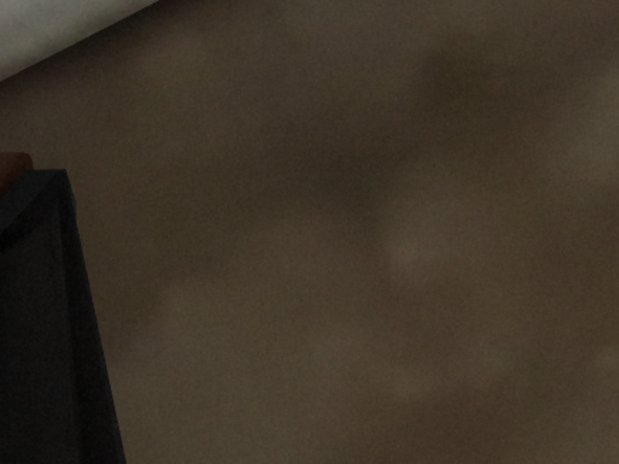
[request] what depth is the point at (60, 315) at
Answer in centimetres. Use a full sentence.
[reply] From the look of it, the point at (60, 315) is 6.2 centimetres from the camera.
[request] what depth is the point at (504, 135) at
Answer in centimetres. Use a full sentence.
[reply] From the look of it, the point at (504, 135) is 13.4 centimetres from the camera.
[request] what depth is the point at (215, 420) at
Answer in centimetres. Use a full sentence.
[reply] From the look of it, the point at (215, 420) is 14.9 centimetres from the camera.
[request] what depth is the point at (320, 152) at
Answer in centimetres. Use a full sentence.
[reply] From the look of it, the point at (320, 152) is 13.6 centimetres from the camera.
